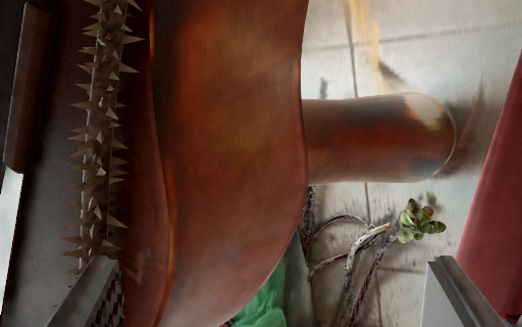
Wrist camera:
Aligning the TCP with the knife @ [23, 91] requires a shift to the left.
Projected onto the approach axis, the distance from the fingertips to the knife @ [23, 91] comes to 181 millimeters.
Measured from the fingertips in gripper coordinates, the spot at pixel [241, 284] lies 17 millimeters left, 137 millimeters down and 240 millimeters forward.
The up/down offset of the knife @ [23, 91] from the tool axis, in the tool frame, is 14 millimeters up.
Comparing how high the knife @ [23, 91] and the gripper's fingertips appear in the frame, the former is higher.
